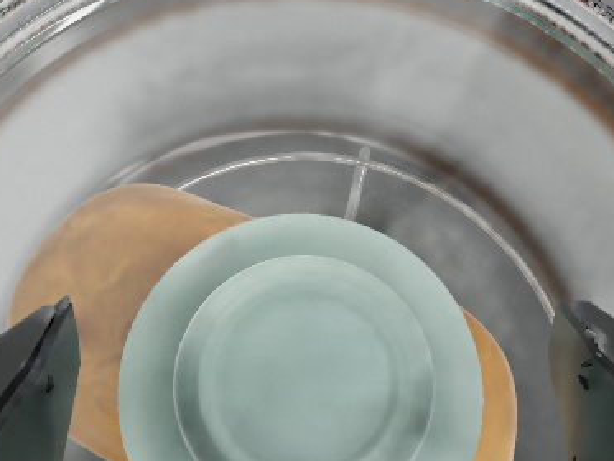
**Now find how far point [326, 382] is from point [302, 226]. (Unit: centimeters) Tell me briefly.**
Approximately 3.4 cm.

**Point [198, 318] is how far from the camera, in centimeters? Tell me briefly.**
Its depth is about 12.9 cm.

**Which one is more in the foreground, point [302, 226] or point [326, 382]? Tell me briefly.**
Looks like point [326, 382].

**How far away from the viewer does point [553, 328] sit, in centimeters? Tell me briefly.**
13.1 cm or so.

